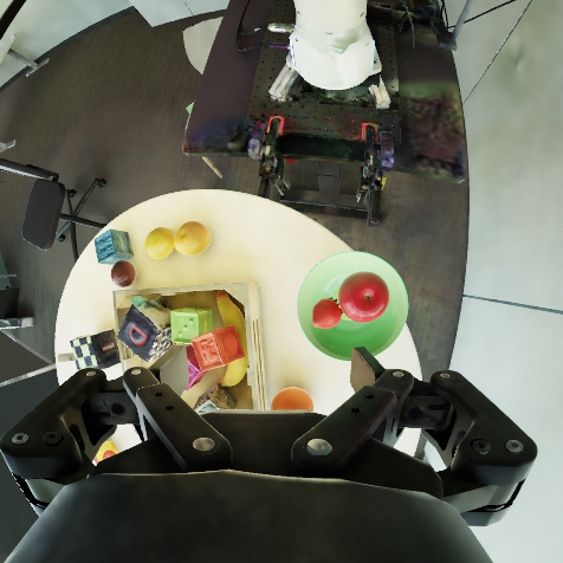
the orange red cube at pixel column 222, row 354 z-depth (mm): 406
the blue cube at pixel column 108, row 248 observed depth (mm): 483
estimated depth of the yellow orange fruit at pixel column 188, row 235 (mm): 449
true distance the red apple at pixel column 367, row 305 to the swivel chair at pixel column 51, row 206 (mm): 1904
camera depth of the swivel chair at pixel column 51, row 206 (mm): 1332
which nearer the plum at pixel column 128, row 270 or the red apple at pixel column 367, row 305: red apple
